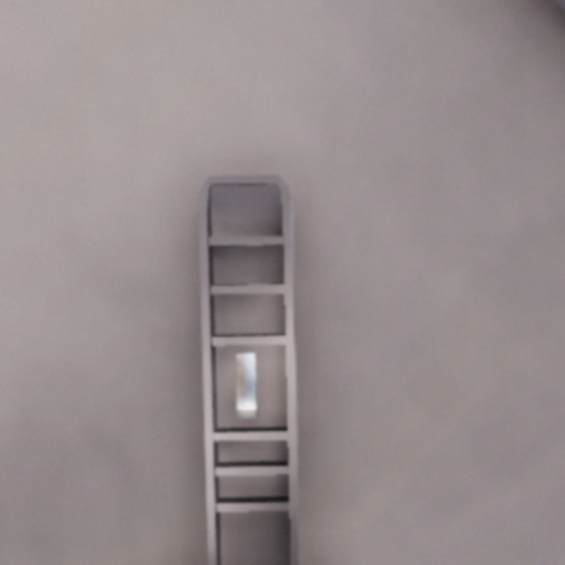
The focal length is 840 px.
From the camera's viewpoint, is the spot at pixel (x=446, y=527) closer in than the spot at pixel (x=244, y=288)? Yes or no? No
What depth does the camera see the spot at pixel (x=350, y=94) at? Measure in cm. Leave out the unit. 13.2
Which one is closer up, the spot at pixel (x=235, y=233) or the spot at pixel (x=45, y=13)? spot at pixel (x=235, y=233)
What is the direct line distance between the spot at pixel (x=235, y=233) and the spot at pixel (x=446, y=527)? Measure in cm. Leave out the unit. 5.9
